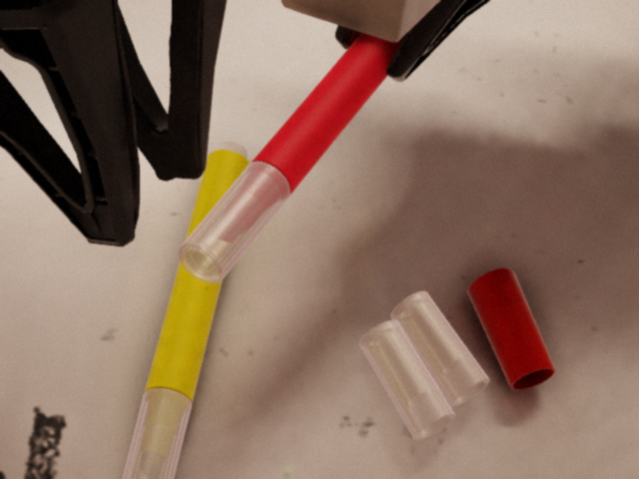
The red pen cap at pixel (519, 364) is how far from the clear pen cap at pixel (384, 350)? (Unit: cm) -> 4.5
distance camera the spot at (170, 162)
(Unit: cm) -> 35.3
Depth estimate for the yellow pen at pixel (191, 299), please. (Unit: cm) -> 41.9
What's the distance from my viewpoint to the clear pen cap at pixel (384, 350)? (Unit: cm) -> 42.6
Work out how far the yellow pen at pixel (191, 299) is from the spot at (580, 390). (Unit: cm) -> 13.6
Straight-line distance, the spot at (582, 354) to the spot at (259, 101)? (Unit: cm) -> 14.7
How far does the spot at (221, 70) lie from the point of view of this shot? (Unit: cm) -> 49.0
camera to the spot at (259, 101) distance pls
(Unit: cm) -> 48.6
